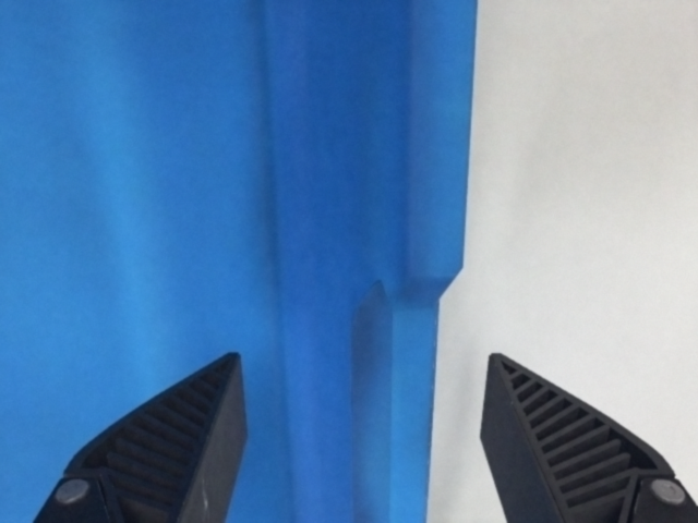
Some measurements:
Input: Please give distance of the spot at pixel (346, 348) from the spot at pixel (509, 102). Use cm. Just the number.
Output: 9.5
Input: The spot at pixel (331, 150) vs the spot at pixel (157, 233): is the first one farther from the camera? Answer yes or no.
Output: no
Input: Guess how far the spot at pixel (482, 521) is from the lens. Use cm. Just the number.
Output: 24.5
